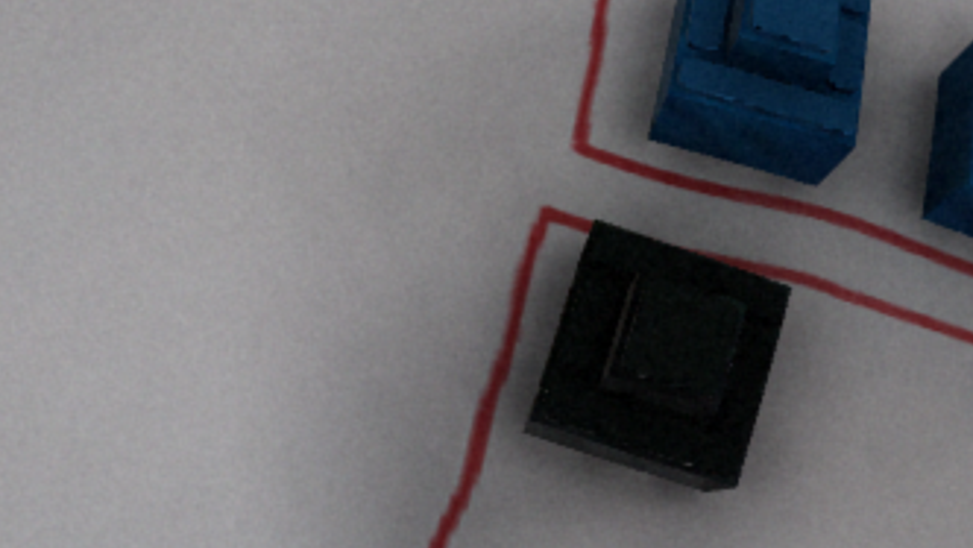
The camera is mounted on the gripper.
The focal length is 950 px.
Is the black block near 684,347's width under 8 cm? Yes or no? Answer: yes
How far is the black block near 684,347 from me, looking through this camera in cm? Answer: 12.6 cm
